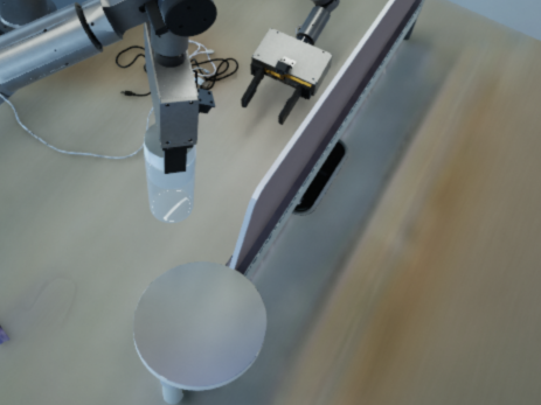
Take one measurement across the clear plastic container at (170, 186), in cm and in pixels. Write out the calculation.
Physical span ~ 6.5 cm
Edges: (147, 185), (193, 187)
Span in pixels = sqrt((193 - 147)**2 + (187 - 185)**2) = 46 px
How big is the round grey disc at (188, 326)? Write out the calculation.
Physical span ~ 18.5 cm
Edges: (133, 326), (266, 326)
Span in pixels = 266 - 133 = 133 px
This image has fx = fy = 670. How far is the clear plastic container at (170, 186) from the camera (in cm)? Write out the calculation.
Distance from the camera = focal length * physical span / span in pixels = 670 * 6.5 / 46 = 94.7 cm
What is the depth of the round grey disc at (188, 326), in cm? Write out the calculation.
Distance from the camera = focal length * physical span / span in pixels = 670 * 18.5 / 133 = 93.2 cm
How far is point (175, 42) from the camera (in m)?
0.739
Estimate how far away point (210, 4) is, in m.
0.632
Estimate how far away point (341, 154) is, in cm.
137.4
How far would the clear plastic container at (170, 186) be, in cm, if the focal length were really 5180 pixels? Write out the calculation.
Distance from the camera = focal length * physical span / span in pixels = 5180 * 6.5 / 46 = 732.0 cm
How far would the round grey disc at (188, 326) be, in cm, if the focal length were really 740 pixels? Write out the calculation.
Distance from the camera = focal length * physical span / span in pixels = 740 * 18.5 / 133 = 102.9 cm
